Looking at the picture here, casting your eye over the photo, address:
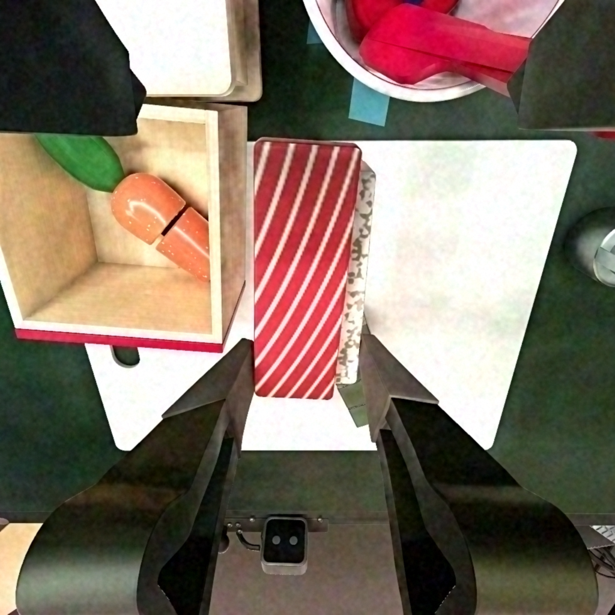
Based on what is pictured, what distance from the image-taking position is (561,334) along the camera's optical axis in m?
0.32

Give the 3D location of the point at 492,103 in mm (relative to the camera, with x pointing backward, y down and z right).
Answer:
(-246, -129, 117)

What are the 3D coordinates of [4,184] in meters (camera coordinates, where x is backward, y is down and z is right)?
(-0.190, -0.060, -0.148)

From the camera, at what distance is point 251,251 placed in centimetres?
28.5

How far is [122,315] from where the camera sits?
22.4 cm

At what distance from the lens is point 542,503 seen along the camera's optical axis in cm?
7.0

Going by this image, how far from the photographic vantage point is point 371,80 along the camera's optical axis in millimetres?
144

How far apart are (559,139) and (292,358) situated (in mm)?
251

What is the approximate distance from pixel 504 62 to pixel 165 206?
0.18 m

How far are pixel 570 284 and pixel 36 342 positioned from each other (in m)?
0.43

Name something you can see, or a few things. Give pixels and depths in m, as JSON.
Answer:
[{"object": "toy vegetable", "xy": [185, 233], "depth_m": 0.241}, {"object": "red utensil", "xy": [415, 53], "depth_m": 0.166}]

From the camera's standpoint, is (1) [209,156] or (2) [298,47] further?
(2) [298,47]

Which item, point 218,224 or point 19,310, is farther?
point 19,310

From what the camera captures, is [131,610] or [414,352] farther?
[414,352]

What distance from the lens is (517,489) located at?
0.253 feet

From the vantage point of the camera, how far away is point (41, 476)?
400 mm

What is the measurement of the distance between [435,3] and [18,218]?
23.9cm

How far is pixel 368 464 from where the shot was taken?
15.41 inches
